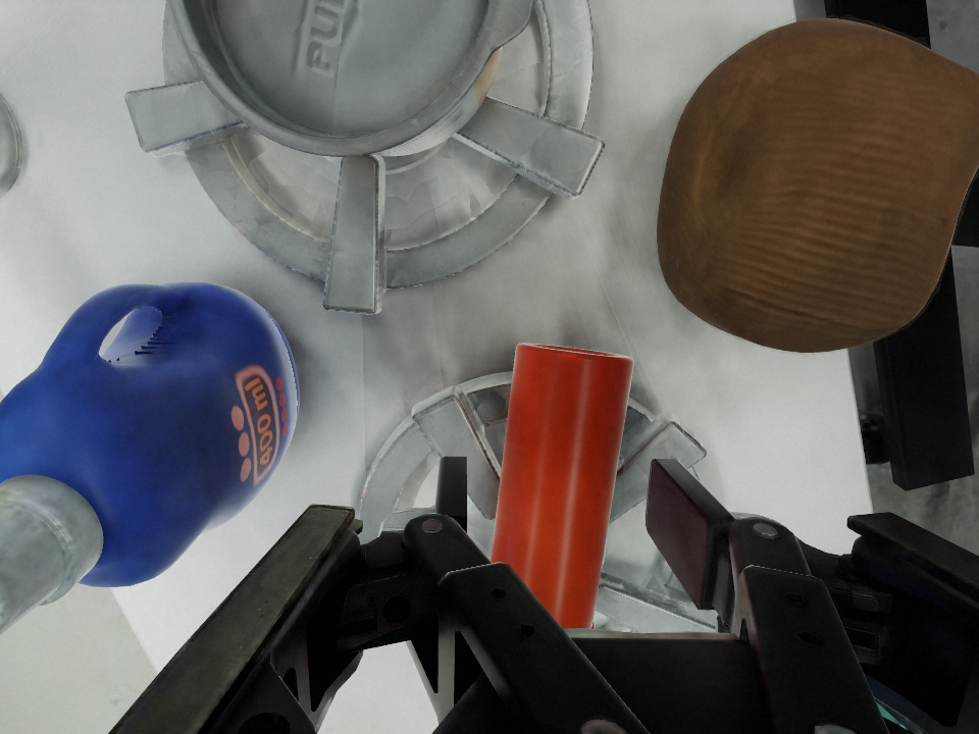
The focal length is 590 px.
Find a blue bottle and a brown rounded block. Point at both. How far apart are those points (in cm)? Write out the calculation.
Blue bottle: at (228, 383), depth ~ 15.6 cm
Brown rounded block: at (774, 205), depth ~ 12.6 cm
Offset in the image plane ~ 13.4 cm
Depth offset = 15.6 - 12.6 = 3.0 cm
Distance = sqrt(offset in the image plane**2 + depth offset**2) = sqrt(13.4**2 + 3.0**2) = 13.7 cm
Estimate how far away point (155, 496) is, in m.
0.126
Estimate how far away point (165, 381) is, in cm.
13.8
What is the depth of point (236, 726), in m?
0.069
